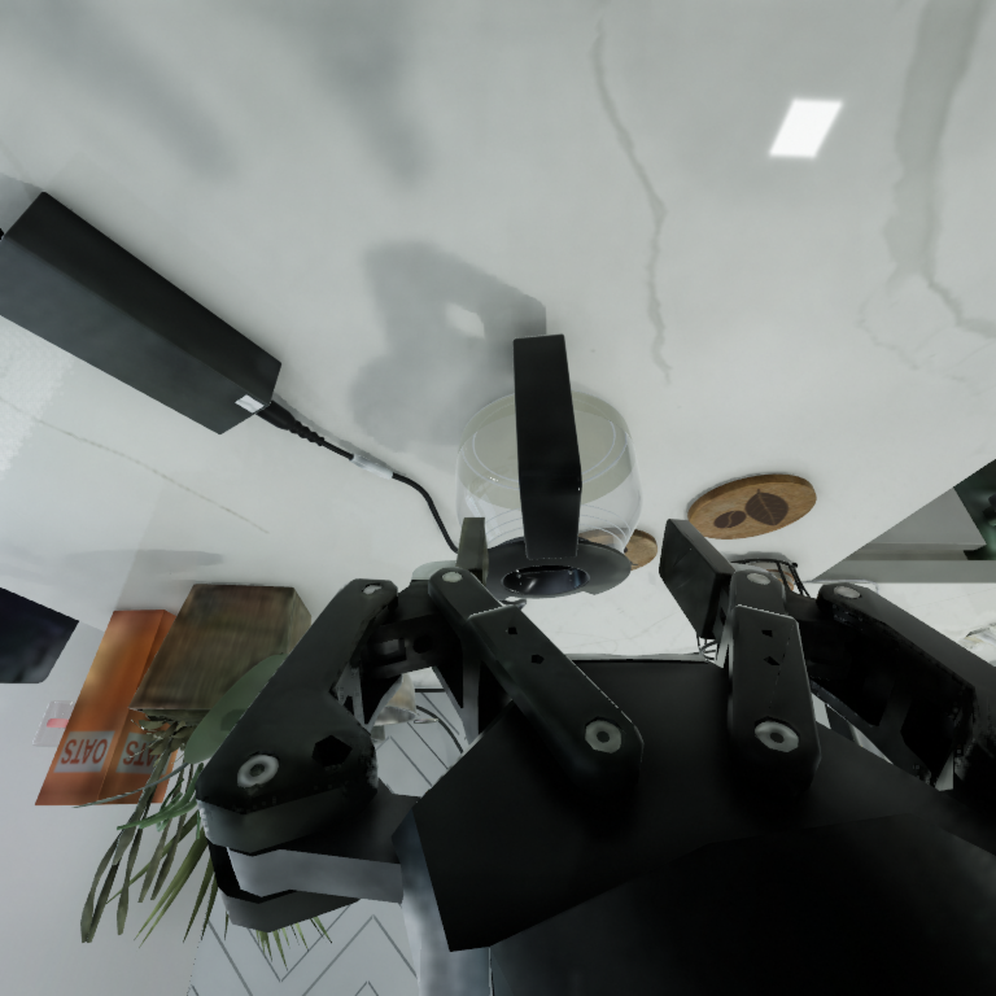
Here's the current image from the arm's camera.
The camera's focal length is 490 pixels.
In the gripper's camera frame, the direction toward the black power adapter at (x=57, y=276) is up.
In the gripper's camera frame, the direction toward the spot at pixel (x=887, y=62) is up.
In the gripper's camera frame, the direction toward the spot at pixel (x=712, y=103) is up.
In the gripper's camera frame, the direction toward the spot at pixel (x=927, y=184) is up.
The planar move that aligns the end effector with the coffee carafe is 1 cm to the left and 0 cm up.
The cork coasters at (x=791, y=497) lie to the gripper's right.
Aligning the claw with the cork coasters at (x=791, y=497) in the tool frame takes 21 cm to the right and 7 cm down.
